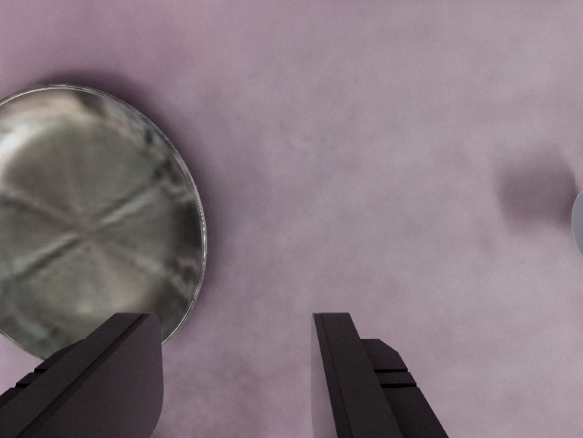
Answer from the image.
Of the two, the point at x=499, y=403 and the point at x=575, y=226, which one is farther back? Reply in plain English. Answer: When the point at x=499, y=403 and the point at x=575, y=226 are compared by camera distance, the farther is the point at x=499, y=403.
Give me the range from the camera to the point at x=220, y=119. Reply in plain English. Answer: The camera's distance to the point at x=220, y=119 comes out to 18.6cm.
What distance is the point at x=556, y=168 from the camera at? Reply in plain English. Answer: In camera coordinates, the point at x=556, y=168 has a depth of 16.6cm.
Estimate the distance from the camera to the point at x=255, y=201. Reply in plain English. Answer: Relative to the camera, the point at x=255, y=201 sits at a depth of 19.0cm.
